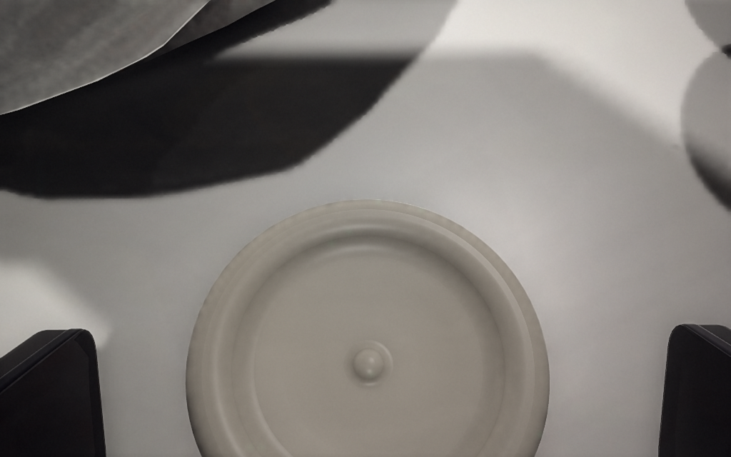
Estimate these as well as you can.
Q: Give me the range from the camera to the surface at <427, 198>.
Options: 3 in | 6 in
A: 6 in
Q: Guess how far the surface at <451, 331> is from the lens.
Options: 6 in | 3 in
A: 3 in
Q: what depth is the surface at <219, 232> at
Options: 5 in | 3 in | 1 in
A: 5 in
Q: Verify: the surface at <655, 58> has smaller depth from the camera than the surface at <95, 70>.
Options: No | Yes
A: No
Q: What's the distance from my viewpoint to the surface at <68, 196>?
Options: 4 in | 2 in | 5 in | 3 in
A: 5 in
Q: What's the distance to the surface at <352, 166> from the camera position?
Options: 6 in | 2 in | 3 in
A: 6 in
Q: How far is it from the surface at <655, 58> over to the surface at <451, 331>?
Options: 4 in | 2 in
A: 4 in
